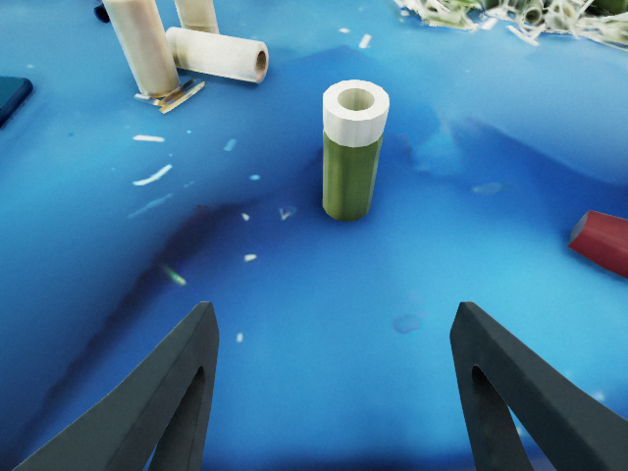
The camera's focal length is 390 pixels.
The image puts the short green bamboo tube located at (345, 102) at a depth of 166 millimetres.
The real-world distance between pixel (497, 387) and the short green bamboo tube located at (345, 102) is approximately 126 millimetres.
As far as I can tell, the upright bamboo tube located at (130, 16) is 221 millimetres from the camera.
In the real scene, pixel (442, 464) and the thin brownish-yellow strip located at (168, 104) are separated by 248 millimetres, point to point.
